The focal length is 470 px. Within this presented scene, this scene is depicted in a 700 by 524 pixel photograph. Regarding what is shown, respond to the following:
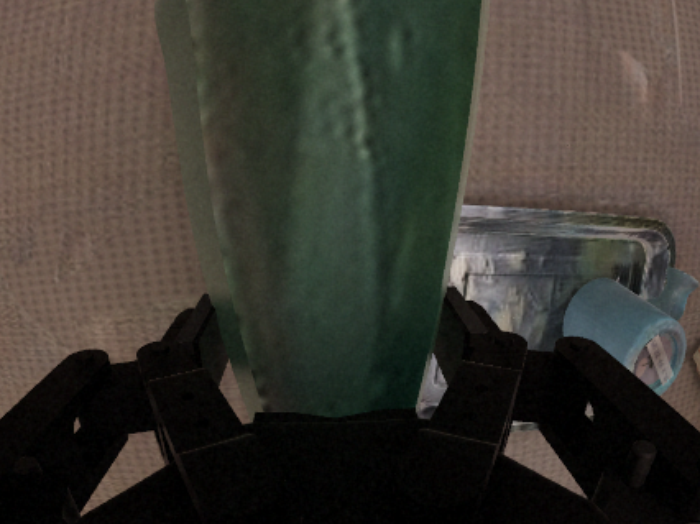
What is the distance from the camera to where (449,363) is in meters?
0.131

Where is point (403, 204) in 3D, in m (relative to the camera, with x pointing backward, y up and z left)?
(-0.105, 0.013, -0.012)

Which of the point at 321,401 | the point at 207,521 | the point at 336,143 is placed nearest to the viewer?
the point at 207,521

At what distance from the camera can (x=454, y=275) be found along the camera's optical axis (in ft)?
1.135

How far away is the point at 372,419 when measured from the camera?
0.085 metres

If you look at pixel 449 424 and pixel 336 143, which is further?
pixel 336 143

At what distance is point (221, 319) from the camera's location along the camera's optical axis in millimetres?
129

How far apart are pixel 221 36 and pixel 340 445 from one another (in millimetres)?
88

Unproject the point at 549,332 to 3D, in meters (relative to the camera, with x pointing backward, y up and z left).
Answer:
(-0.368, -0.060, -0.168)

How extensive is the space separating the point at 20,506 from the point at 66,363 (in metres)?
0.041

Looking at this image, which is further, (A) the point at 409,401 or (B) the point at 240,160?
(A) the point at 409,401

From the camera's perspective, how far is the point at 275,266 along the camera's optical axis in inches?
4.16

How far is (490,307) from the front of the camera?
35.6 centimetres

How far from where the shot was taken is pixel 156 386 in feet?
0.265

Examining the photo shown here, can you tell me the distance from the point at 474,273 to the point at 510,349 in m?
0.249

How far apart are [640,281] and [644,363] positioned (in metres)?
0.120

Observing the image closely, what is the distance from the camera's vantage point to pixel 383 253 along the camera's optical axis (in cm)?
10.6

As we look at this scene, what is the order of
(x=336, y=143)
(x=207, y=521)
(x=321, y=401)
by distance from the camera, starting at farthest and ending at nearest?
(x=321, y=401), (x=336, y=143), (x=207, y=521)

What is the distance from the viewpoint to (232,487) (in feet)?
0.180

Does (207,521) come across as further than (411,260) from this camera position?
No

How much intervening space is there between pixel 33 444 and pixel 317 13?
0.101m

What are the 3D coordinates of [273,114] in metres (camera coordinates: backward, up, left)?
(-0.096, 0.032, 0.016)
